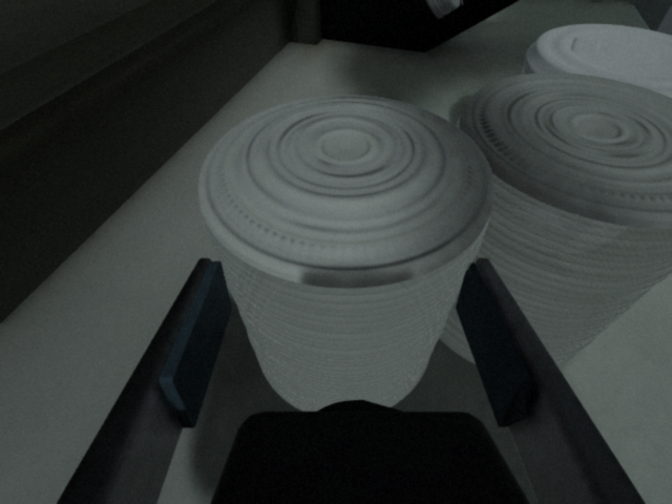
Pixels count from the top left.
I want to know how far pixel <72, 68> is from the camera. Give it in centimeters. 18 cm
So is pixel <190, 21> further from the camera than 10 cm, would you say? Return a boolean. true
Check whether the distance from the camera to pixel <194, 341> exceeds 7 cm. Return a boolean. true
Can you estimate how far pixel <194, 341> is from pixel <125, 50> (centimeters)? 20 cm
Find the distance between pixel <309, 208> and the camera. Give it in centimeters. 10 cm
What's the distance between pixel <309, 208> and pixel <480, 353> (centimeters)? 6 cm
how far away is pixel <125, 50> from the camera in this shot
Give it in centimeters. 21 cm
